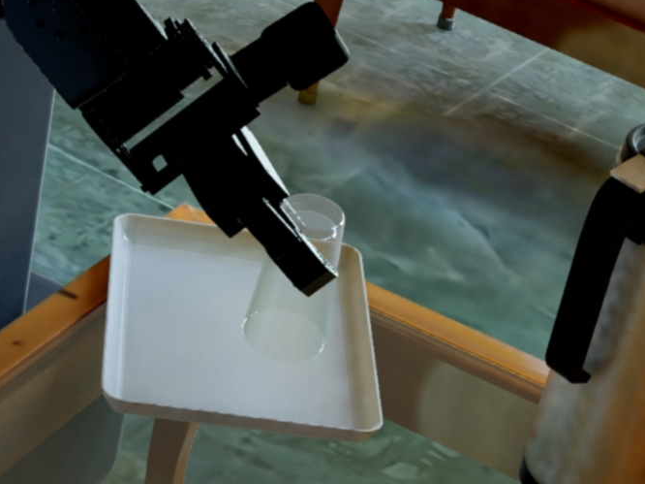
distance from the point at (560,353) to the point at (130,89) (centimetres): 36
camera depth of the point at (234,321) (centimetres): 166
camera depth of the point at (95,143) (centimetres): 267
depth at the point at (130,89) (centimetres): 133
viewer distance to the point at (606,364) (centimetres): 144
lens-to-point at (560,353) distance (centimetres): 142
